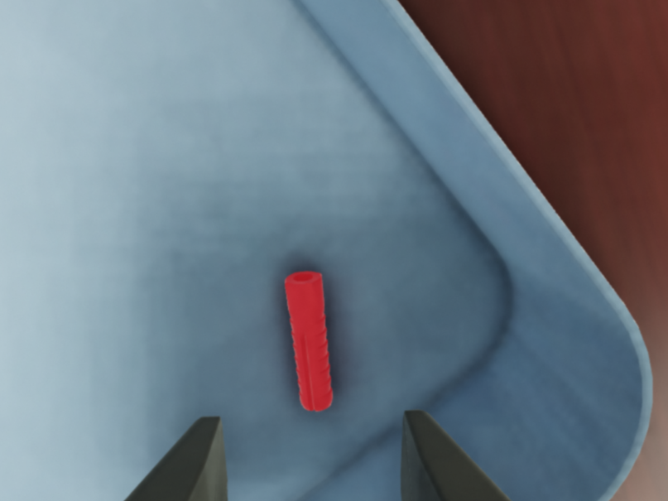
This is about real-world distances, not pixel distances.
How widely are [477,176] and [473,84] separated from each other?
0.091 feet

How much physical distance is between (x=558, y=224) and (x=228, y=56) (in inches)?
2.33

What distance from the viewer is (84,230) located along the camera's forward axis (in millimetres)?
138

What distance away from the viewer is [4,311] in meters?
0.141

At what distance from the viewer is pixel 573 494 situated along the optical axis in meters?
0.122

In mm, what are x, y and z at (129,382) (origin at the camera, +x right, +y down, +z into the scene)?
(-37, 24, 148)

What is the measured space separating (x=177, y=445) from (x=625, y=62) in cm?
9.7

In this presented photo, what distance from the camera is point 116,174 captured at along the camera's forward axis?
0.445 ft

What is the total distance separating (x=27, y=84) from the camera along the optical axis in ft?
0.425

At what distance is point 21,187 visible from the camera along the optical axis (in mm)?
135

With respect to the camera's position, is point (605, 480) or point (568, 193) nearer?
point (605, 480)

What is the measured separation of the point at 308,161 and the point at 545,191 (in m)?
0.043

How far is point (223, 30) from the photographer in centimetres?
13.0

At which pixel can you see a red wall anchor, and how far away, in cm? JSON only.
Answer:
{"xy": [300, 299], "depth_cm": 13.9}

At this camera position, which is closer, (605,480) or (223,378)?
(605,480)

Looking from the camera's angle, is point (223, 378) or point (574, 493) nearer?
point (574, 493)

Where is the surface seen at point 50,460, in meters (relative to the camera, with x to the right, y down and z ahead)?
(-0.052, 0.039, 0.152)

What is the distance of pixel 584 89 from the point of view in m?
0.140
